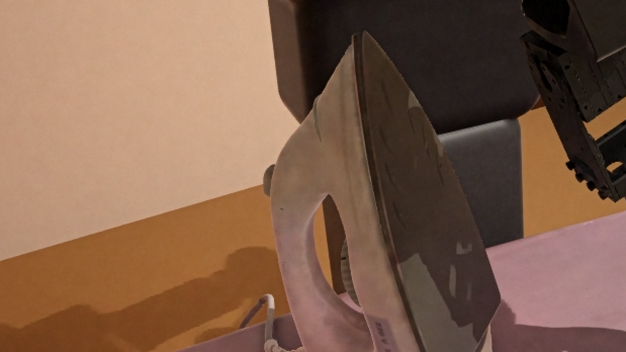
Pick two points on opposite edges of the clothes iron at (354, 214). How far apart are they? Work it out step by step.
Actual size ≈ 17.8 cm
Edge pixels: (268, 167), (500, 296)
Size in the image = sqrt((500 - 268)^2 + (296 - 167)^2) = 265 px
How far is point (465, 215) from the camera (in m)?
0.59
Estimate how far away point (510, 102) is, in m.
0.83
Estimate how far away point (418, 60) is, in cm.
77.0
